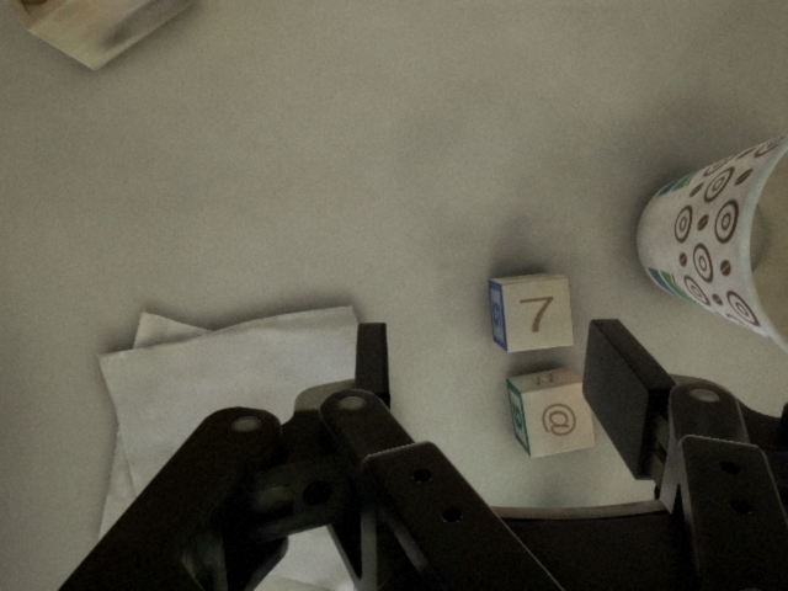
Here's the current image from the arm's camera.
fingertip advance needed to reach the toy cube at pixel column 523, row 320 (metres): 0.111
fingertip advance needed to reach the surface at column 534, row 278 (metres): 0.122
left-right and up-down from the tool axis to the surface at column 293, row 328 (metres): 0.064 left / 0.050 down
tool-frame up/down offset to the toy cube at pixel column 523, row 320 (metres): 0.038 down
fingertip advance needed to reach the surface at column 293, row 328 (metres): 0.134
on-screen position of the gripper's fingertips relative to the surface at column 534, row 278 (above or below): below
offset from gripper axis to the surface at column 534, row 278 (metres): 0.045 right / 0.023 down
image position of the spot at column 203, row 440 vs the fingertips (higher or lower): lower
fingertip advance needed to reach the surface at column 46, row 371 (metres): 0.132
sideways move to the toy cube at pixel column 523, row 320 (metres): 0.038 right
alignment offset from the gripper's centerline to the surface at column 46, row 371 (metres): 0.179 left / 0.069 down
